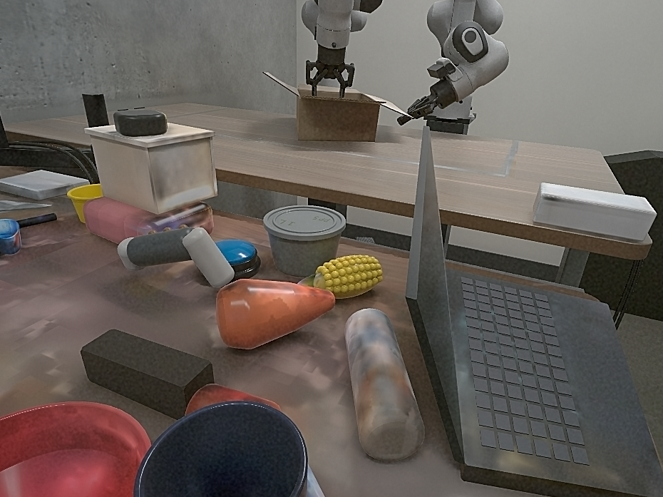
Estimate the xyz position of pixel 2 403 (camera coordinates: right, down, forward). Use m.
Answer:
(-0.291, 0.137, 0.373)

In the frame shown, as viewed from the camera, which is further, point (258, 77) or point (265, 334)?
point (258, 77)

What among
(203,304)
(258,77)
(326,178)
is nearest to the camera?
(203,304)

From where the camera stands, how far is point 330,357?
1.439 feet

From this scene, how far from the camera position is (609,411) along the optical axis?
1.175 feet

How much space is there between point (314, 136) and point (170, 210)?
543mm

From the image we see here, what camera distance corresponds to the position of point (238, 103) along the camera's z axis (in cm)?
197.9

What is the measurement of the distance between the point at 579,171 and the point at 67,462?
1.012 metres

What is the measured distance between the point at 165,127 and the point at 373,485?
0.556 m

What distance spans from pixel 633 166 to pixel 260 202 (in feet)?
5.920

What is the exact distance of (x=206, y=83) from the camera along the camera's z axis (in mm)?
1766

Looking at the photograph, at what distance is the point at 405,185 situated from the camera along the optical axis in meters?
0.751

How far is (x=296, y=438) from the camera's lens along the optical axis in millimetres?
229

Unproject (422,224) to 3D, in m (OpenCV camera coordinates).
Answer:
(0.077, -0.021, 0.346)

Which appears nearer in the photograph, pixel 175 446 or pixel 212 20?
pixel 175 446

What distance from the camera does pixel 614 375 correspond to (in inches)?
15.73

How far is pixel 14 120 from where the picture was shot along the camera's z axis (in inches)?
45.46
